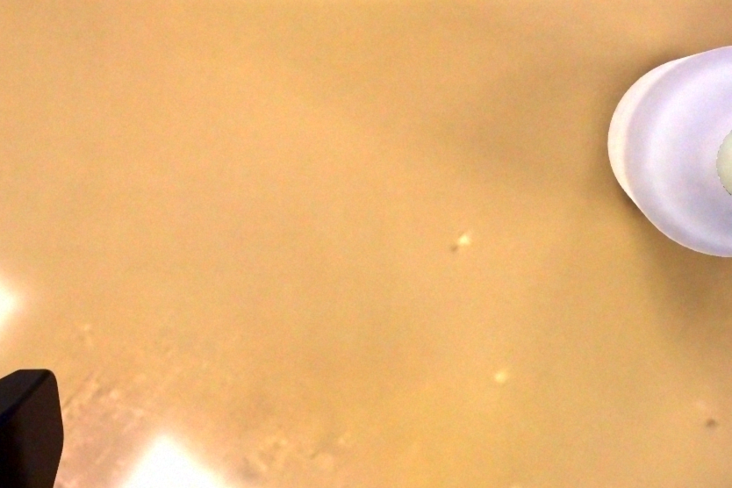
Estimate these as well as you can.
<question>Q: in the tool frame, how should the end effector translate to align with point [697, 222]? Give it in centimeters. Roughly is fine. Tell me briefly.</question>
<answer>The offset is 6 cm right and 0 cm up.</answer>
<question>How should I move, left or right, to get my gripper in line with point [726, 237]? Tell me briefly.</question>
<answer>That's right.</answer>
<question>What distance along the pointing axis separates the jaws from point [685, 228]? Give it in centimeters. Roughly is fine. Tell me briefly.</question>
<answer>7 cm.</answer>
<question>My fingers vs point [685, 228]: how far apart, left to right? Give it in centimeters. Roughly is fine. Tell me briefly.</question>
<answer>Maybe 6 cm right.</answer>
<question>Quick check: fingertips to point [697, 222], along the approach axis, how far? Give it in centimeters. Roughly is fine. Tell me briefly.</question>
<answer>Around 7 cm forward.</answer>
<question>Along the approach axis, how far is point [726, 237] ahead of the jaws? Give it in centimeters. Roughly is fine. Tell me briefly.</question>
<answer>Approx. 6 cm.</answer>
